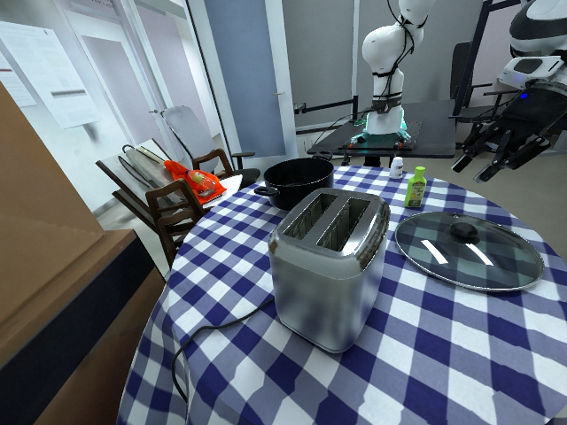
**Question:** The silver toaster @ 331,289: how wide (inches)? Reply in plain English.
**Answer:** Around 7.4 inches across.

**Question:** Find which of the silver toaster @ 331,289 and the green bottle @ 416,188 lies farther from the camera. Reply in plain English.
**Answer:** The green bottle is more distant.

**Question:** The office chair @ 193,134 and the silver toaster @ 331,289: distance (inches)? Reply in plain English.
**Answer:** roughly 74.7 inches

